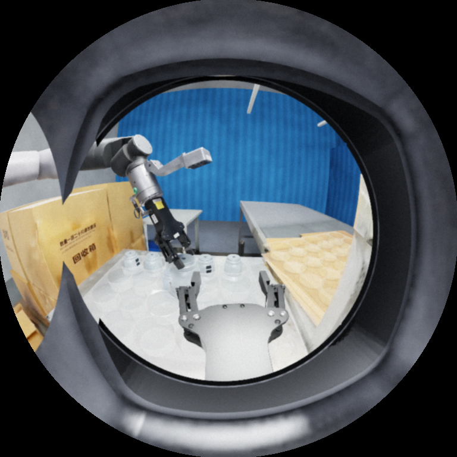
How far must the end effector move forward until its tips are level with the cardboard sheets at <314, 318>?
The cardboard sheets at <314, 318> is 6.7 cm ahead.
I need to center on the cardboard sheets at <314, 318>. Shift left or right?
From what I can see, right.
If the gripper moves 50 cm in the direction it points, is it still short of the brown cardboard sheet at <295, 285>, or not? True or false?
False.
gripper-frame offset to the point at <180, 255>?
It's 10.6 cm left, 6.3 cm down and 15.7 cm forward in the gripper's frame.
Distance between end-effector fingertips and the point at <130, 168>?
Around 28.3 cm to the point at <130, 168>.
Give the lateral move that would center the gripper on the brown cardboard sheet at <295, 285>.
Best guess: 23.5 cm right.
